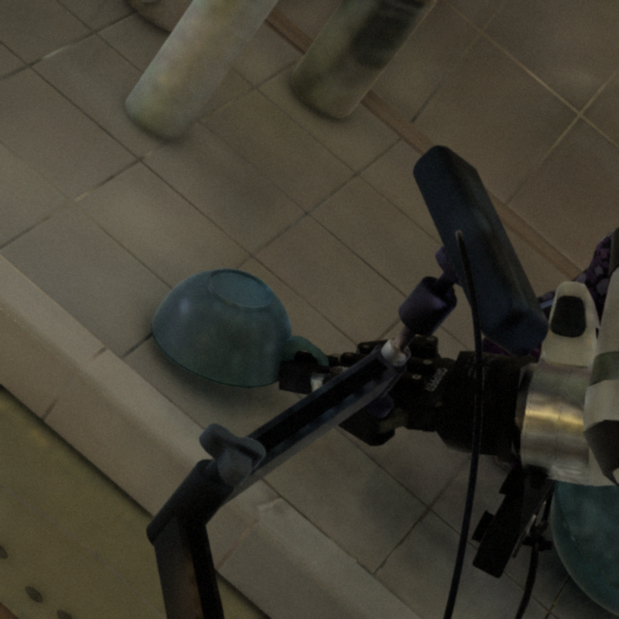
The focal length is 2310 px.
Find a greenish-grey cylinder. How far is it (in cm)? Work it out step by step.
Location: (342, 85)
Opposite edges: (329, 18), (388, 64)
Size in pixels = sqrt((388 - 329)^2 + (64 - 18)^2) = 75 px
Physical size: about 6.5 cm
Distance from the camera = focal length * physical size / size in pixels = 2310 * 6.5 / 75 = 200.2 cm
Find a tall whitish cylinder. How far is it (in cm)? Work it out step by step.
Location: (194, 47)
Opposite edges: (169, 35), (225, 75)
Size in pixels = sqrt((225 - 169)^2 + (75 - 35)^2) = 69 px
Physical size: about 5.3 cm
Distance from the camera = focal length * physical size / size in pixels = 2310 * 5.3 / 69 = 177.4 cm
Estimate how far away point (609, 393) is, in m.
1.42
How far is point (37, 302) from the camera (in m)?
1.57
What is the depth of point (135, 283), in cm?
165.9
